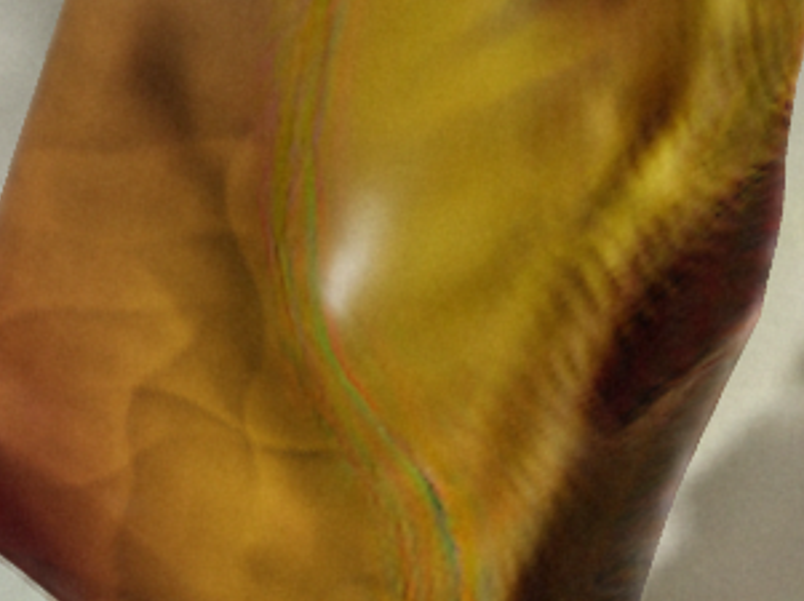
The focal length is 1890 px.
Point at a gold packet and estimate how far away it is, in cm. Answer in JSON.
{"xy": [407, 385], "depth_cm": 15.4}
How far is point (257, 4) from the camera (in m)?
0.152
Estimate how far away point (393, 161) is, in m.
0.149
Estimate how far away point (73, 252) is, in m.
0.163
